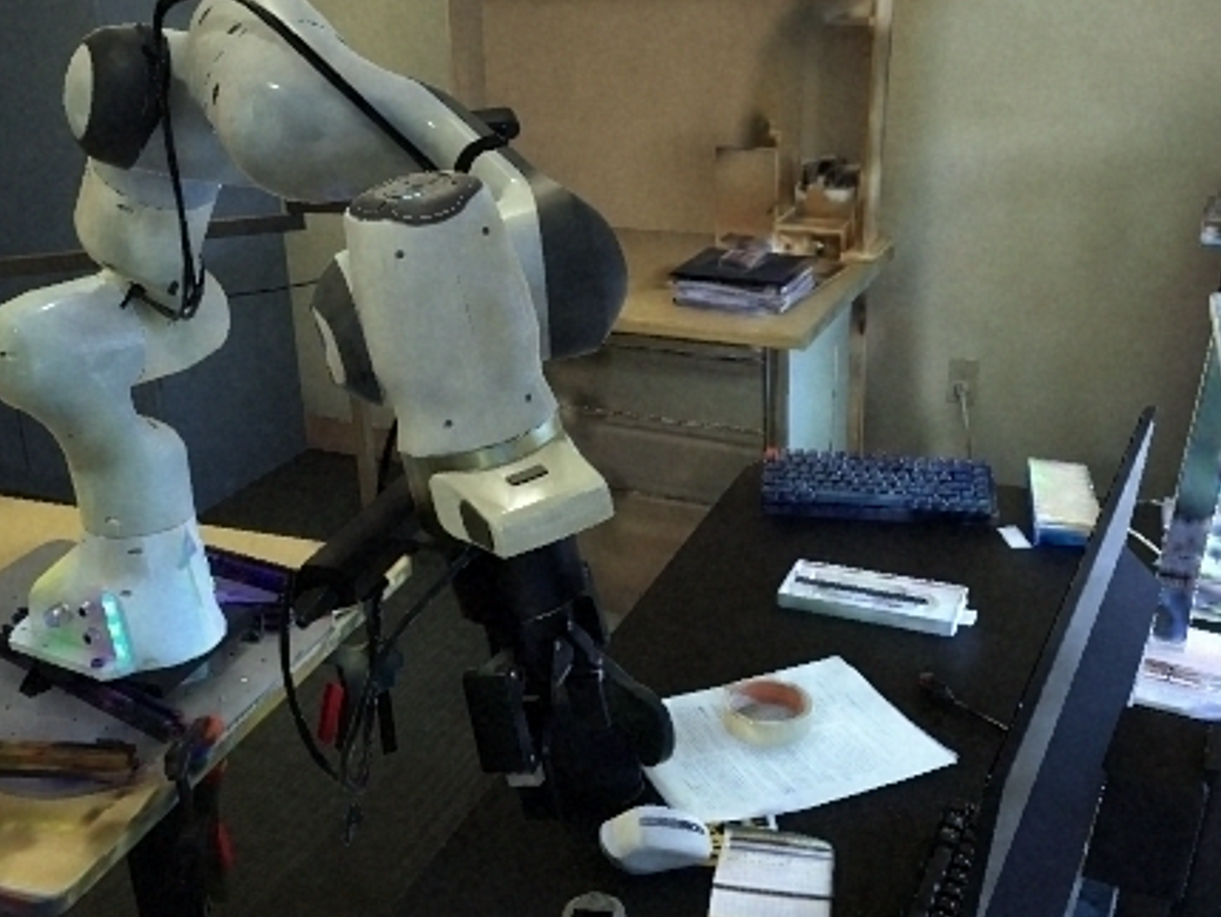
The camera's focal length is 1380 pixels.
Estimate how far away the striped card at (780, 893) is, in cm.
114.8
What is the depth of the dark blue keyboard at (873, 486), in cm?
186.2
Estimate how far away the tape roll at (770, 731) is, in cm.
136.4
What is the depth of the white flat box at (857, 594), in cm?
159.1
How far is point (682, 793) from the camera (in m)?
1.297
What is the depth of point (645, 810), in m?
1.220
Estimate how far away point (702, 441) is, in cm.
275.9
